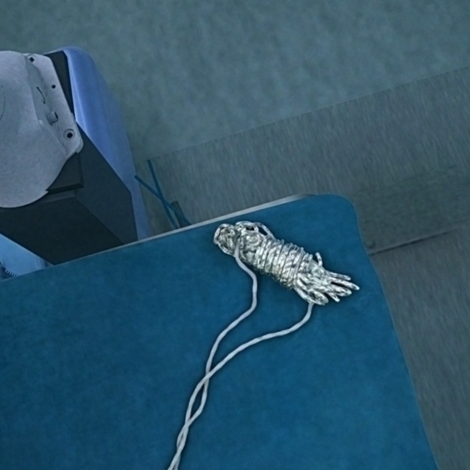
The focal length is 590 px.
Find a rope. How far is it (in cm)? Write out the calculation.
Pixel: (284, 261)
Opposite edges: (223, 223), (344, 296)
Span in the image = √((344 − 223)² + (296 − 223)²) = 141 px
Physical span ≈ 17.7 cm
Distance = focal length × physical span / span in the image = 590 × 17.7 / 141 = 74.1 cm
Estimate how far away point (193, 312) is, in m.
0.743
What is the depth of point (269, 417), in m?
0.705
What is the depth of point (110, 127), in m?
1.265
